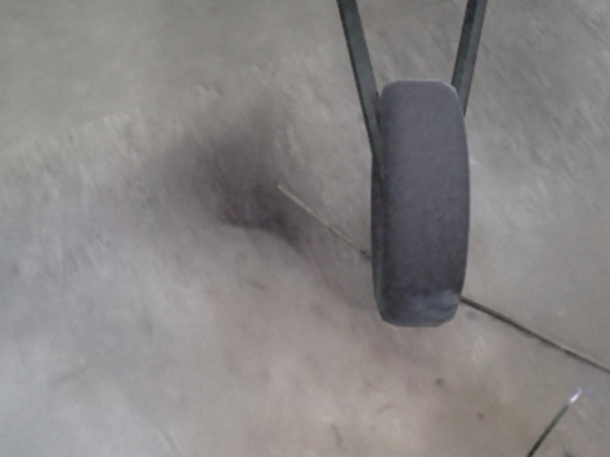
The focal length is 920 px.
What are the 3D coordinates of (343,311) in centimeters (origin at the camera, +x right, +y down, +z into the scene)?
(5.7, 12.3, 136.9)

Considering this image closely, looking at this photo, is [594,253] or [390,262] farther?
[594,253]

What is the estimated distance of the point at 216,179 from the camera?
58.49 inches

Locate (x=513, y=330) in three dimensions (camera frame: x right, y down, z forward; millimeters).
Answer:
(306, 150, 1349)

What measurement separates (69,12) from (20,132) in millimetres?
266

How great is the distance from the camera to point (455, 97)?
3.833 feet

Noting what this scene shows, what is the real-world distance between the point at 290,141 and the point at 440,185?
473mm

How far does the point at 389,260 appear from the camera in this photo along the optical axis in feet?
3.686

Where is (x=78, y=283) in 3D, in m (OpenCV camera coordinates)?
(-0.343, 0.083, 1.398)

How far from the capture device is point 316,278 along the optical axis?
1.396 m

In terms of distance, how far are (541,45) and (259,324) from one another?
2.346ft

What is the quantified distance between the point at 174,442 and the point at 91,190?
0.442 meters

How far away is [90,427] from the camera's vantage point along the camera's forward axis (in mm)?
1287

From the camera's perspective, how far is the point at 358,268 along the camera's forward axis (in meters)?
1.404

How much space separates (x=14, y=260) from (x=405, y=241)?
0.650m

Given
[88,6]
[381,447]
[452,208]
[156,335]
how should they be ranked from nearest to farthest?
[452,208] → [381,447] → [156,335] → [88,6]

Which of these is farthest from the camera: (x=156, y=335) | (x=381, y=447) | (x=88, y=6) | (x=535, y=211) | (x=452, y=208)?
(x=88, y=6)

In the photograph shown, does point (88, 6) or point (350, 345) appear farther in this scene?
point (88, 6)

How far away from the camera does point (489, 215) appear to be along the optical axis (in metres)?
1.446

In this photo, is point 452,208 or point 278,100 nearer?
point 452,208

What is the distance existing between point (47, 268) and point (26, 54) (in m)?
0.430

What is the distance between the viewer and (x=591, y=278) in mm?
1389

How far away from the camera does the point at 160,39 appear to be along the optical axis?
1.632m
